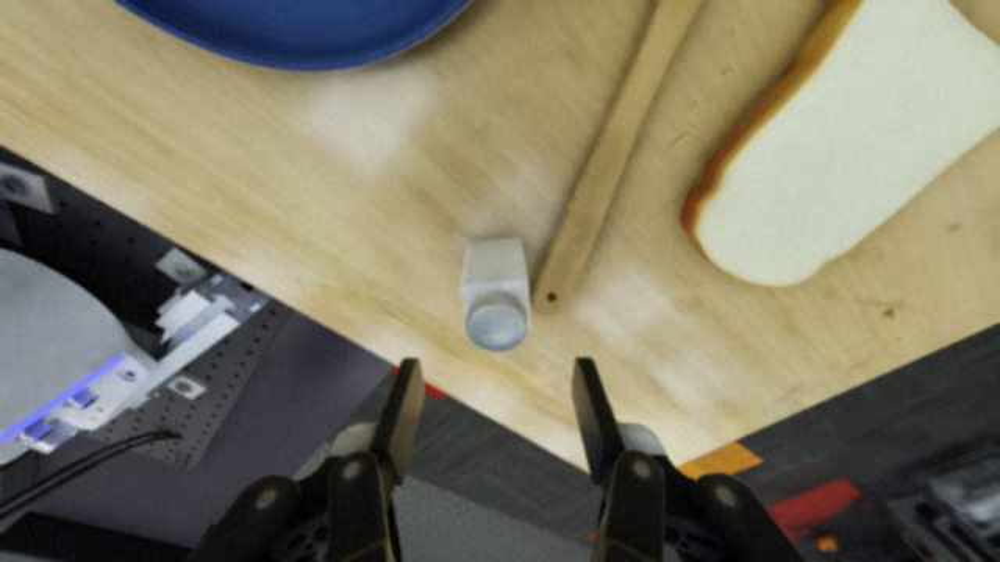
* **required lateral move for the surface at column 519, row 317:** right
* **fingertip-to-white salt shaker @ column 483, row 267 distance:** 5.5 centimeters
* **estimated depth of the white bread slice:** 14.6 centimeters
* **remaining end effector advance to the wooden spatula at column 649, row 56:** 8.1 centimeters
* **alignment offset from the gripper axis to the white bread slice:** right: 16.2 centimeters, then up: 8.0 centimeters
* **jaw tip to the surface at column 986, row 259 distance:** 34.1 centimeters
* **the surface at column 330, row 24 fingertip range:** 17.3 centimeters
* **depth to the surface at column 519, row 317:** 14.0 centimeters
